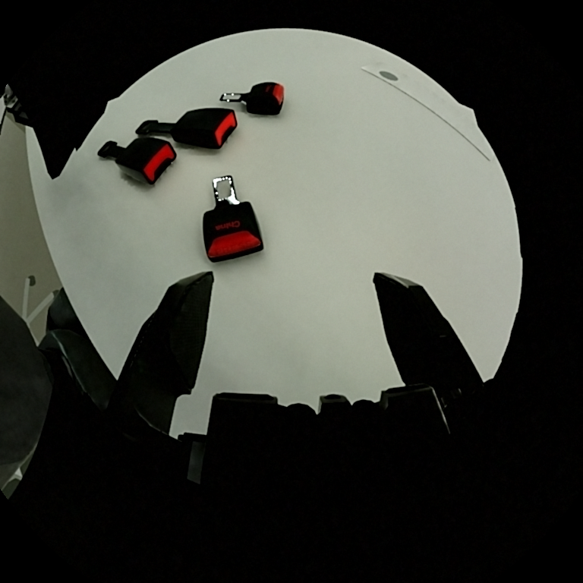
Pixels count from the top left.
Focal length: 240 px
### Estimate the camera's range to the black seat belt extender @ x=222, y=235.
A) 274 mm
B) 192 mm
B)

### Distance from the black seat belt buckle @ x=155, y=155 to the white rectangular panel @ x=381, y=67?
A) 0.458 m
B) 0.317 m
A)

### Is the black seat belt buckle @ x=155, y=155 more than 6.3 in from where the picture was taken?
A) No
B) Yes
B)

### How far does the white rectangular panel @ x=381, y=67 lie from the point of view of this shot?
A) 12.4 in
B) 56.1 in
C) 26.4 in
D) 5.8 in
A)

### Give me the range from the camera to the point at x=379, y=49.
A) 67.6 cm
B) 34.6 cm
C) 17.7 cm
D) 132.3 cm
B)

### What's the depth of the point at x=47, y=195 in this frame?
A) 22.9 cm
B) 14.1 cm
A)

